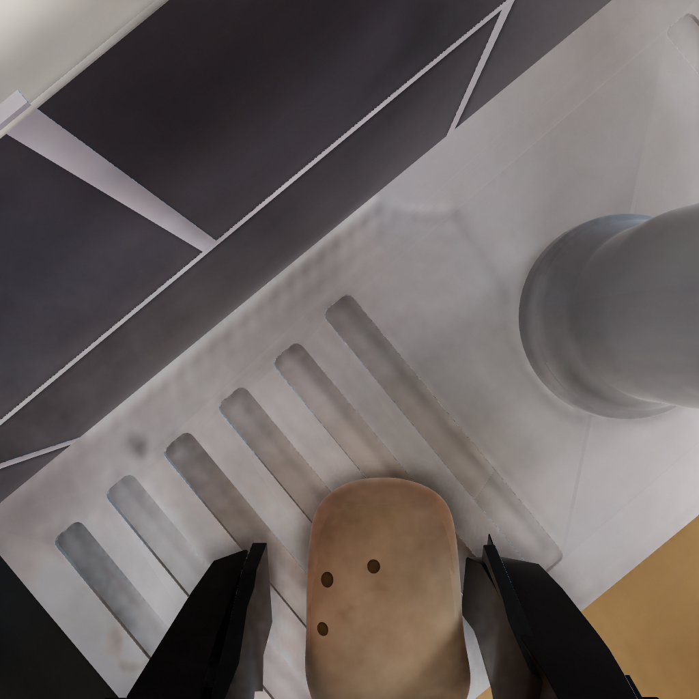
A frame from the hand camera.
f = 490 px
(1) Figure out the three-component gripper-frame offset to the spot at pixel (513, 363).
[A] left 38mm, up 47mm, forward 31mm
[B] right 38mm, down 47mm, forward 31mm
[C] left 38mm, down 47mm, forward 31mm
[D] right 38mm, up 47mm, forward 31mm
Solution: D
(2) how far do I still have to push forward to be even with the spot at pixel (690, 199)
[A] 45mm
[B] 90mm
Solution: A
(3) left or right to line up w/ the spot at pixel (690, 199)?
[A] right
[B] left
Solution: A
(4) left or right of the gripper, the spot at pixel (599, 84)?
[A] right
[B] left
Solution: A
(5) Determine if the end effector, advanced 100mm along its pointing direction, would still be short of the spot at pixel (599, 84).
[A] Yes
[B] No
Solution: B
